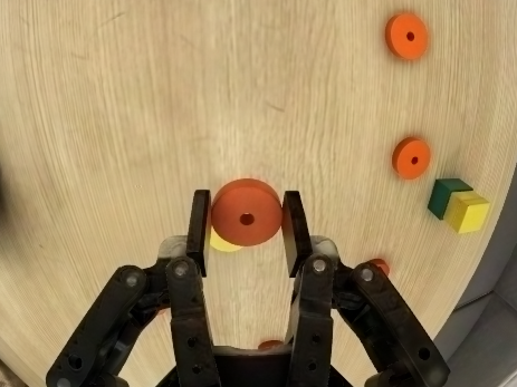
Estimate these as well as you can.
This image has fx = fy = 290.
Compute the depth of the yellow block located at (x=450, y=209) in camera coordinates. About 20.2 cm from the camera.
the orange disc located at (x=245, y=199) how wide Just about 3.5 cm.
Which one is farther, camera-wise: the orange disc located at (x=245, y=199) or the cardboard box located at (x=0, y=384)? The cardboard box, it's more distant.
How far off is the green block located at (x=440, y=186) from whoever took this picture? Approximately 21.6 cm.
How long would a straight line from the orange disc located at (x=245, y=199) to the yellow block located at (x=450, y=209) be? roughly 20.1 cm
